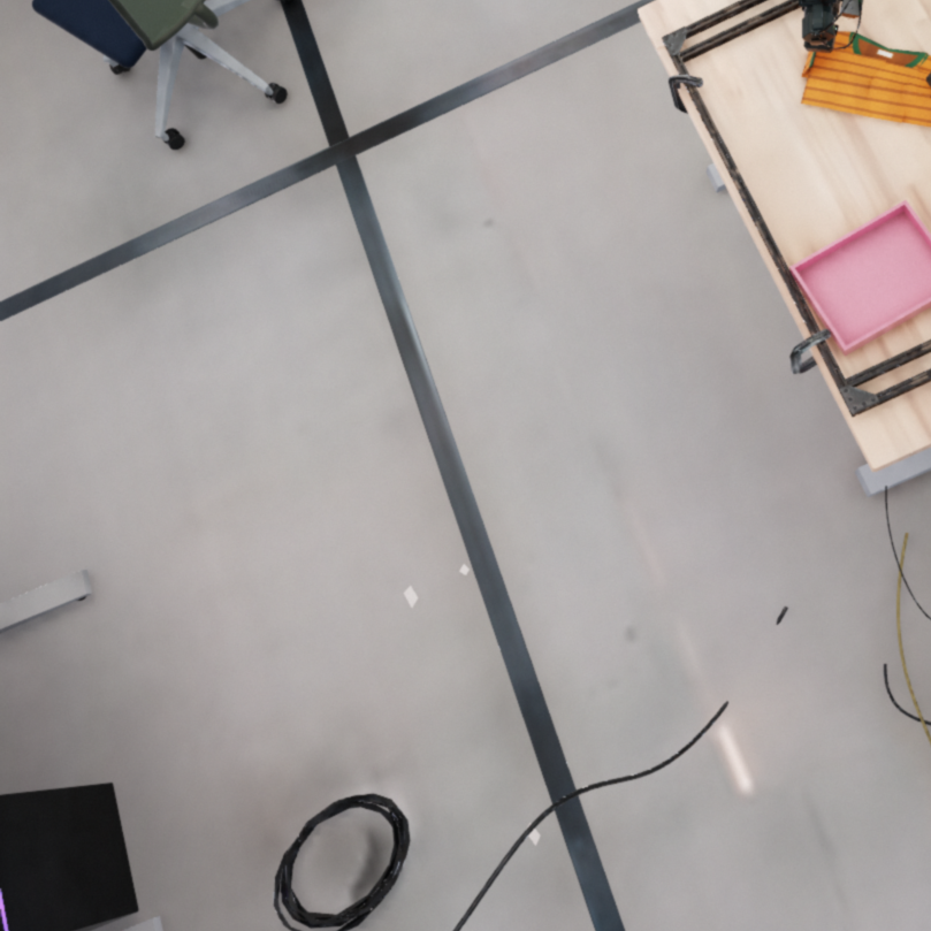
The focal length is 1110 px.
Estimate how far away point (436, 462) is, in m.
3.29
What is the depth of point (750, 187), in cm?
245.7
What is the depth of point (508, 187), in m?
3.49
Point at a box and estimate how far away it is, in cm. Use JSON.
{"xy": [869, 265], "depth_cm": 234.2}
